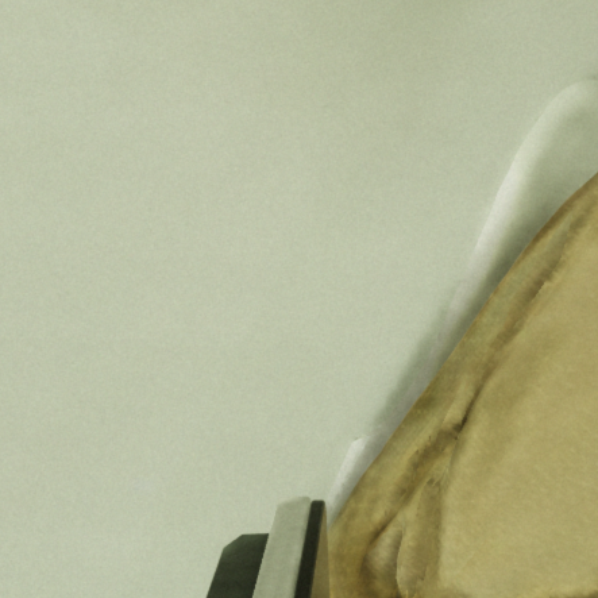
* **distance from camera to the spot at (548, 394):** 21.8 cm
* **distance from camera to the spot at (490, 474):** 22.1 cm
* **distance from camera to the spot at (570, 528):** 21.4 cm
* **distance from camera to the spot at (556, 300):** 22.5 cm
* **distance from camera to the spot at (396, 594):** 24.5 cm
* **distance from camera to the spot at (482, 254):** 26.3 cm
